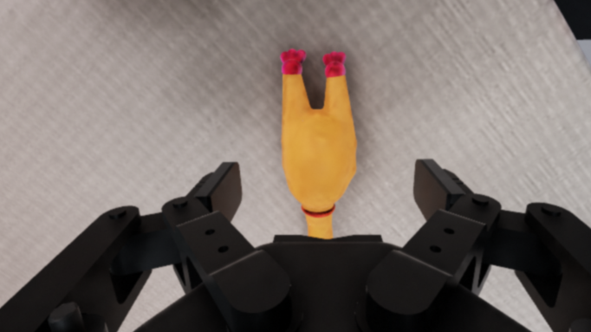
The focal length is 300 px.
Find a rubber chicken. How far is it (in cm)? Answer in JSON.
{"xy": [306, 153], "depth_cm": 17.3}
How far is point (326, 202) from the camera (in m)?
0.18
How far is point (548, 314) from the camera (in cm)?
8.1
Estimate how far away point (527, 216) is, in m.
0.09
